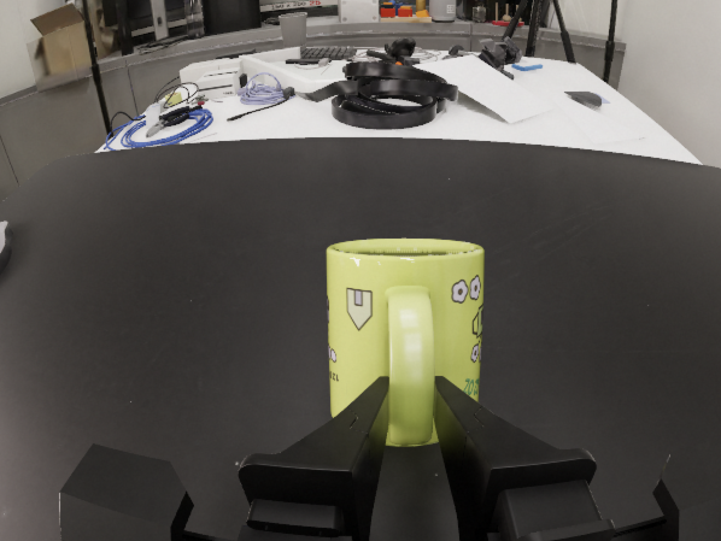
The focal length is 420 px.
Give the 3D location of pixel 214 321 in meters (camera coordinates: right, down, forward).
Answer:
(-0.120, 0.042, 0.326)

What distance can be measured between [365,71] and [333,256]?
0.60m

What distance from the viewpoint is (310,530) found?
8.9 centimetres

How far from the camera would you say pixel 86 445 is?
236 mm

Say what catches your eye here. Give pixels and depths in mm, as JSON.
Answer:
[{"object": "black strap roll", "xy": [368, 110], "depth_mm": 667}, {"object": "white paper sheet", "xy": [505, 90], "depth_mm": 784}, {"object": "purple cable coil", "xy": [267, 100], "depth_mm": 831}, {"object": "blue cable coil", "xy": [192, 116], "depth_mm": 787}]

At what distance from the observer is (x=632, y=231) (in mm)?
388

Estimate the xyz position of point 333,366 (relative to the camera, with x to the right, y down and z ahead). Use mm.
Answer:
(-14, 50, 213)

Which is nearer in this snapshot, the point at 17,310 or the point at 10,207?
the point at 17,310

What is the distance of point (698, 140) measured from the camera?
3.887 ft

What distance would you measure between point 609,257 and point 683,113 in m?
1.51

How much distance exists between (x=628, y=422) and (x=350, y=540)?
23.2 centimetres

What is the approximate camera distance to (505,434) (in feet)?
0.33

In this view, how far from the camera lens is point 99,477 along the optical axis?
0.08 m

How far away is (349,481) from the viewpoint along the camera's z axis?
89 millimetres

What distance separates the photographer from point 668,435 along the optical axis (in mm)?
213

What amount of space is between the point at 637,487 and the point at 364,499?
7.91 inches

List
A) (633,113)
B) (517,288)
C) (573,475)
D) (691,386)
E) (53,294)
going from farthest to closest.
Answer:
(633,113) → (53,294) → (517,288) → (691,386) → (573,475)

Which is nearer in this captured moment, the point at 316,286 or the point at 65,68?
the point at 316,286
